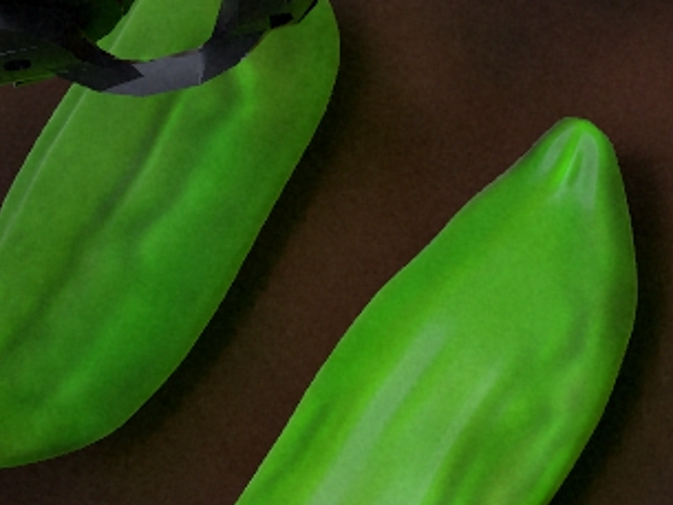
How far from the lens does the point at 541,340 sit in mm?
436

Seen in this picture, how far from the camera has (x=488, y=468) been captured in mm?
435

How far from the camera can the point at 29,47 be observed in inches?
15.44

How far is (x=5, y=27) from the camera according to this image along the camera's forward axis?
387 millimetres

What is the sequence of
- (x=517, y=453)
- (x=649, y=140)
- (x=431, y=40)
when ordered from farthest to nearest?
(x=431, y=40), (x=649, y=140), (x=517, y=453)

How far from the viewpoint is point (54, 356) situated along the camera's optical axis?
19.03 inches

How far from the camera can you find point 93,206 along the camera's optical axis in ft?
1.575

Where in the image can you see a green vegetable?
(98, 241)

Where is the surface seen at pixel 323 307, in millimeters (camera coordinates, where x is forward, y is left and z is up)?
(505, 3, -11)

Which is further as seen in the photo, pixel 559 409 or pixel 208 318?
pixel 208 318

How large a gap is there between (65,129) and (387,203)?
0.221 ft

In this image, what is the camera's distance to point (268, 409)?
1.658 ft

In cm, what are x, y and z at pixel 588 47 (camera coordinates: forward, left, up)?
(48.9, -5.0, 4.1)

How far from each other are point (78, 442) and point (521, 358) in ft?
0.353

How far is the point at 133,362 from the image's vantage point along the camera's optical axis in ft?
1.609

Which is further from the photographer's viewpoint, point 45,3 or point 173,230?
point 173,230

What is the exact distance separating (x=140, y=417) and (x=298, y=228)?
0.174ft

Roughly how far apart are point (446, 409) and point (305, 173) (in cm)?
9.5
